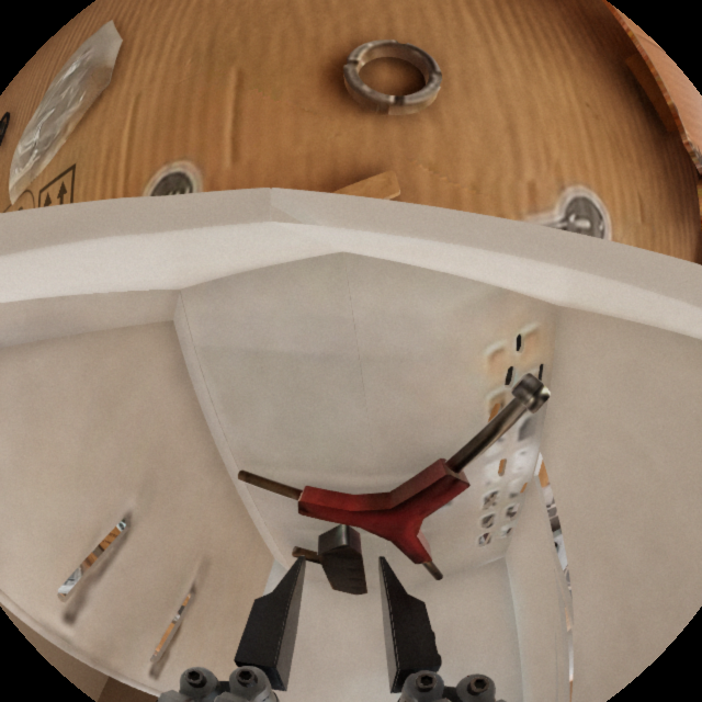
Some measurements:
1. Find the distance between the notched metal ring located at (400, 49) and the camera.
1: 4.5 centimetres
2: 1.6 centimetres
3: 2.6 centimetres
4: 7.5 centimetres
4
2. What's the difference between how far the surface at (372, 636) is and how far the surface at (510, 344) is from the camera?
1: 2.3 centimetres
2: 8.5 centimetres
3: 1.2 centimetres
4: 4.4 centimetres
1
3. Not the pixel distance, the real one: how far is the small black block located at (349, 557) from the notched metal ring located at (400, 49)?
1: 20.4 centimetres
2: 12.5 centimetres
3: 33.4 centimetres
4: 54.5 centimetres
1
